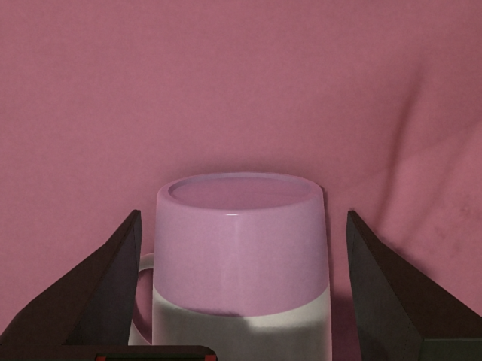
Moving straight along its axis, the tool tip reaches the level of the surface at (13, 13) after 44 mm.
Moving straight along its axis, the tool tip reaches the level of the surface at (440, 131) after 35 mm.
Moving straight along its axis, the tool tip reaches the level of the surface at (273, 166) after 34 mm.
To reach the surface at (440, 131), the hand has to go right.
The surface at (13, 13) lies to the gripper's left.
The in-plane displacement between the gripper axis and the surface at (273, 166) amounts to 14 mm to the right and 20 mm up.
